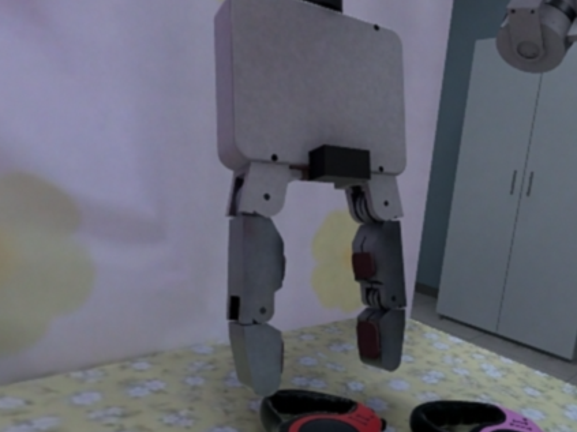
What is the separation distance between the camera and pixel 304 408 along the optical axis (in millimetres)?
385

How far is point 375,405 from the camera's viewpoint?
0.42 m

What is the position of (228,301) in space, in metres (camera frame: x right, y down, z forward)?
(-0.043, 0.065, 0.343)

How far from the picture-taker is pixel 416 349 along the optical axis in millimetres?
558

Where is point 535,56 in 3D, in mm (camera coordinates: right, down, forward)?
(373, -239, 666)

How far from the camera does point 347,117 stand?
366 millimetres

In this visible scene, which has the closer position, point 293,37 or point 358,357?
point 293,37

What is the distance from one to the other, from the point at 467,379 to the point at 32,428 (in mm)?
414

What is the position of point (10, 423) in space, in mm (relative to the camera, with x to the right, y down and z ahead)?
(-214, 163, 373)

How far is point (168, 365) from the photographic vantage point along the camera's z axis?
0.48 m

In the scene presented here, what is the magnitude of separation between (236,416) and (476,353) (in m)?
0.33

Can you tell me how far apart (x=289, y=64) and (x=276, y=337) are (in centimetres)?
19.9

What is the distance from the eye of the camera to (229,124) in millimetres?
332

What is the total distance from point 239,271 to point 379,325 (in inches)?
4.96

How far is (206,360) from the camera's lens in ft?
1.64

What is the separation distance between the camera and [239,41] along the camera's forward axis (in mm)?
333

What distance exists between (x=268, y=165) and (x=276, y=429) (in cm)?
19.5

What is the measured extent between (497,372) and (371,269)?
0.863ft

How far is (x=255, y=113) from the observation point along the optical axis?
33.2 cm
